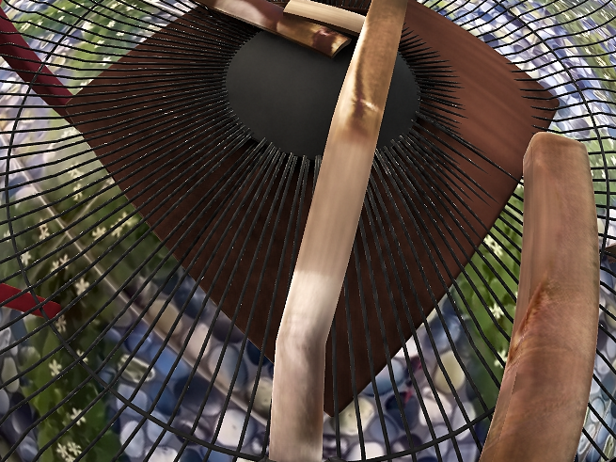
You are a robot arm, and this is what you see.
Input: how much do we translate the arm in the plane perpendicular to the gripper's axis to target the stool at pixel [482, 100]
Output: 10.2 centimetres to the right; 11.7 centimetres up
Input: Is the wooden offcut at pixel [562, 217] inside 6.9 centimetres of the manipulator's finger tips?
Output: no
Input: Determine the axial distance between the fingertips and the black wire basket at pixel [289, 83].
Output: approximately 9.7 centimetres
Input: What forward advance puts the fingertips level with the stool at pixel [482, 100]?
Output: approximately 9.8 centimetres
